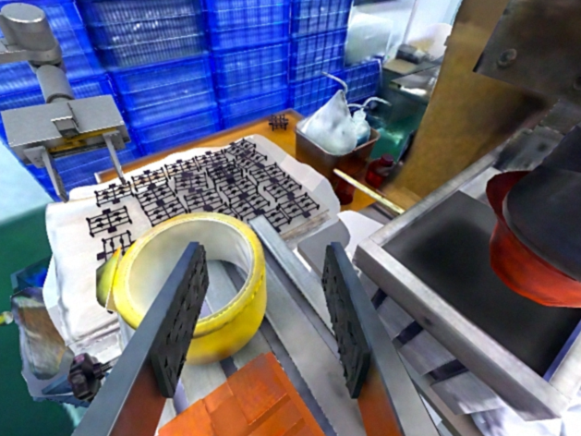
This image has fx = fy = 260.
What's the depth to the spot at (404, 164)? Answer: Somewhere near 39.4 centimetres.
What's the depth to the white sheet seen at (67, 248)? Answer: Somewhere near 37.9 centimetres.
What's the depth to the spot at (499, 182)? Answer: Somewhere near 13.2 centimetres.
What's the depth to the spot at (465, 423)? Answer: Somewhere near 21.0 centimetres.
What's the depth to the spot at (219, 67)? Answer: Somewhere near 132.4 centimetres.
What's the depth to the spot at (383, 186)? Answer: Somewhere near 42.9 centimetres.
